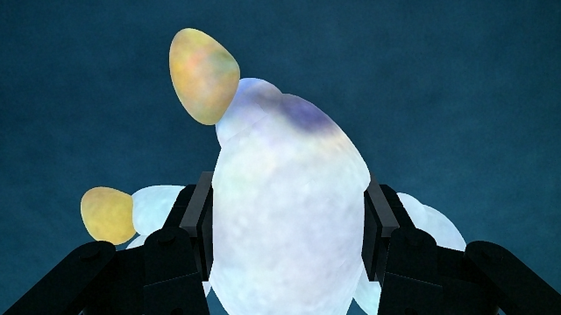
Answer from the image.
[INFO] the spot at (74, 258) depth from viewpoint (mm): 90
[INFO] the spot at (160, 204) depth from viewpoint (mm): 147
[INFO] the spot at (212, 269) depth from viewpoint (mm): 125
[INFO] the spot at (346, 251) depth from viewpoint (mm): 117
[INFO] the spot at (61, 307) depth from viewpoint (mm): 76
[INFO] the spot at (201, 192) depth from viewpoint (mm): 120
